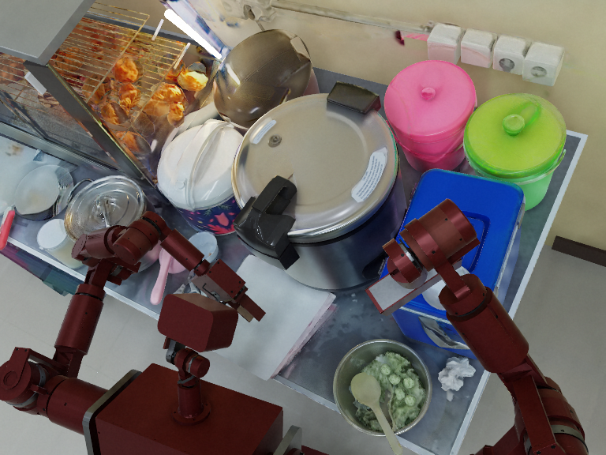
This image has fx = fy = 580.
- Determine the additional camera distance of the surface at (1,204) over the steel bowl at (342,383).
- 55 cm
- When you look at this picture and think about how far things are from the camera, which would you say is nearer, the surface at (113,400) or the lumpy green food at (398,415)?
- the surface at (113,400)
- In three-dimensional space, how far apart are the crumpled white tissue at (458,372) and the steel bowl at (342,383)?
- 26 cm
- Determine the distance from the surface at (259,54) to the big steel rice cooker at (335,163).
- 55 cm
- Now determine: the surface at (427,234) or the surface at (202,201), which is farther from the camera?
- the surface at (202,201)
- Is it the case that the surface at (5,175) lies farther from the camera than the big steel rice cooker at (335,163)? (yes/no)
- yes
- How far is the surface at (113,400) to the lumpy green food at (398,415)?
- 60 cm
